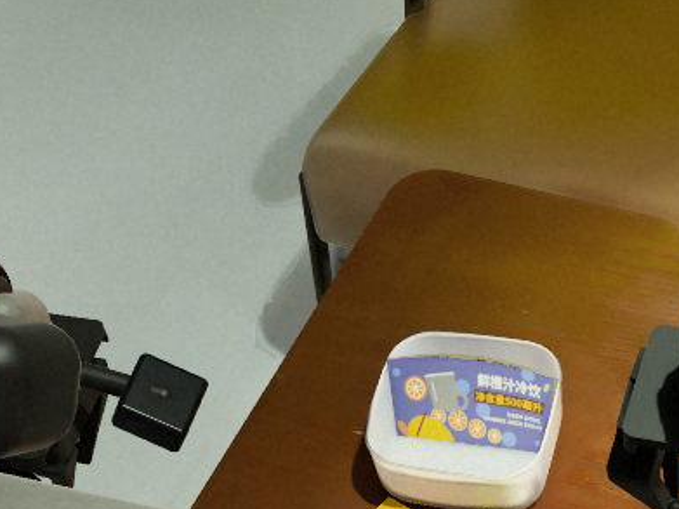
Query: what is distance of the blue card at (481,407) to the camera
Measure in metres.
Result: 1.25
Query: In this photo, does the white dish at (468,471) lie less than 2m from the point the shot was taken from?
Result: yes
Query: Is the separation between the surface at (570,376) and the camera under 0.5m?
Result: no
